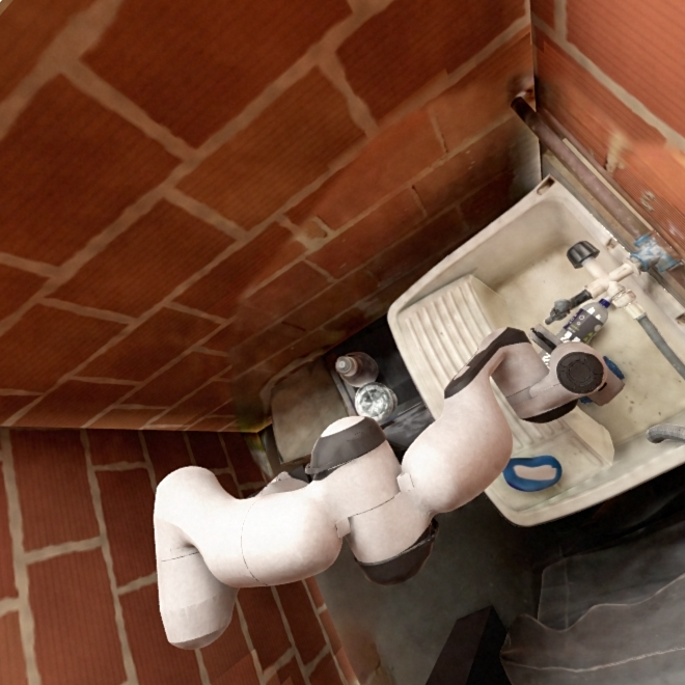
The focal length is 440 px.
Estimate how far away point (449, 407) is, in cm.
67.1
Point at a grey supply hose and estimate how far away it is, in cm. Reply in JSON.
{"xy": [673, 359], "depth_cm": 68.8}
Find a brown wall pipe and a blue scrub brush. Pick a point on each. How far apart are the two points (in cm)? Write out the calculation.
Brown wall pipe: pixel (650, 258), depth ≈ 71.2 cm
Blue scrub brush: pixel (532, 480), depth ≈ 81.9 cm
Difference in the image plane ≈ 43.0 cm
Depth difference = 81.9 - 71.2 = 10.7 cm
Total distance = √(difference in the image plane² + depth difference²) = √(43.0² + 10.7²) = 44.3 cm
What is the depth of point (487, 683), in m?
1.133
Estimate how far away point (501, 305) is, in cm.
113.5
